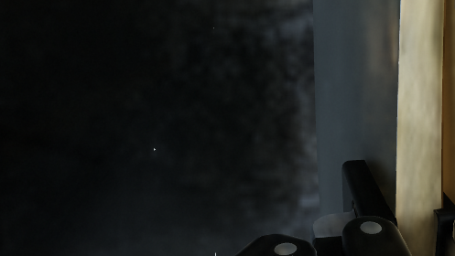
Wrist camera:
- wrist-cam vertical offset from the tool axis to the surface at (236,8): up: 3.8 cm
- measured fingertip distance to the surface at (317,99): 13.6 cm
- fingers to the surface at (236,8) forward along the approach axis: 8.9 cm
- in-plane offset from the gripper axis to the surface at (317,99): left: 0.2 cm, then down: 1.3 cm
